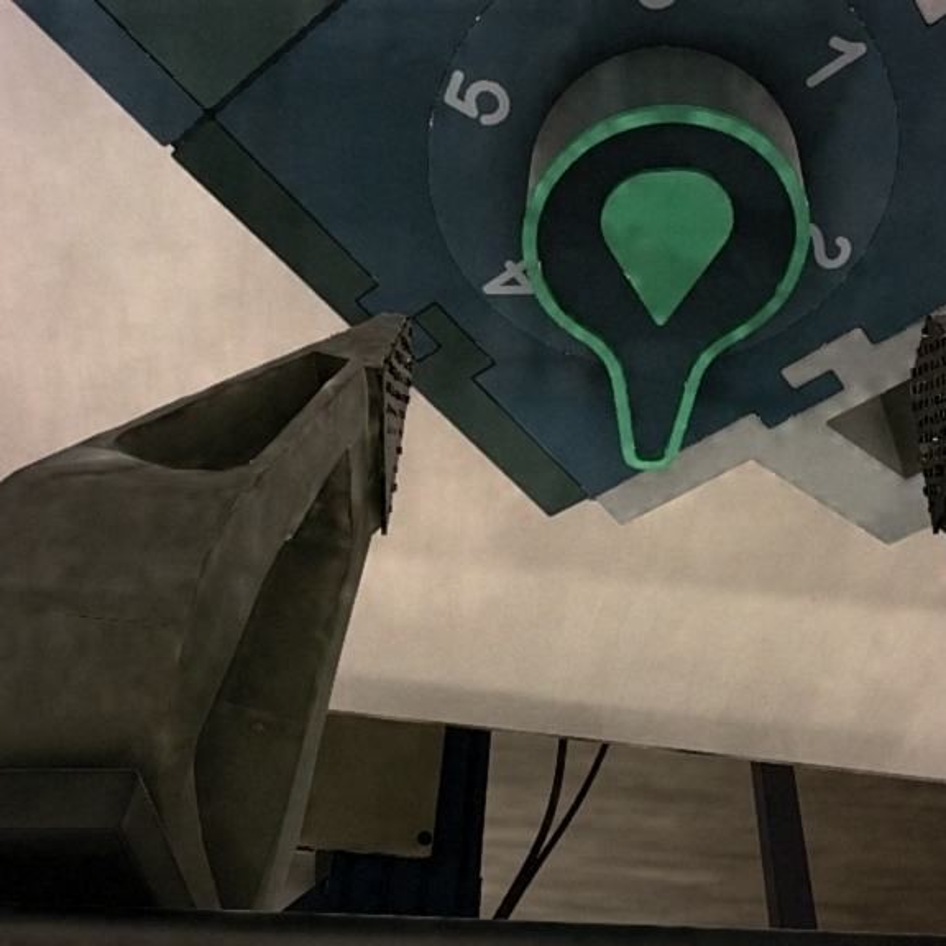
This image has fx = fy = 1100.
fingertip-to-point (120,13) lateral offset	0.080 m left
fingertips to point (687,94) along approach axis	0.021 m
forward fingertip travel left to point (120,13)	0.038 m
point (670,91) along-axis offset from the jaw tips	0.022 m
